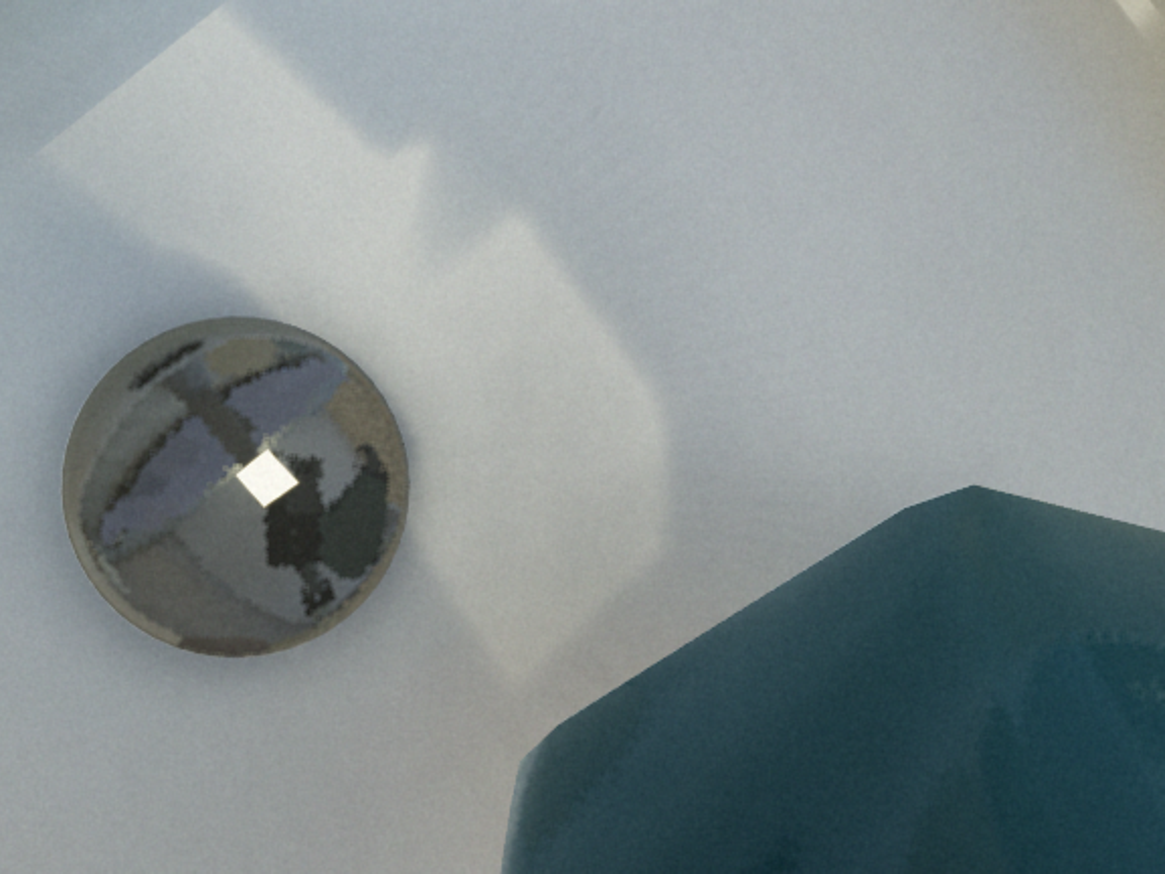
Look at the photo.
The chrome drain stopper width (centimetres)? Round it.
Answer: 7
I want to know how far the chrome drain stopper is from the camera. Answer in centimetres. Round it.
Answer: 21
